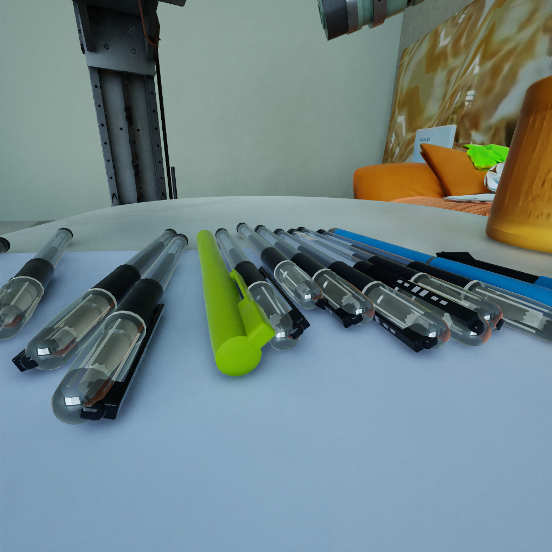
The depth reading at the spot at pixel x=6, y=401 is 7 centimeters.
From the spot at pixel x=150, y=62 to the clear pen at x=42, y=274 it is 78 centimeters.
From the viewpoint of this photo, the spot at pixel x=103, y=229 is 26 centimeters away.
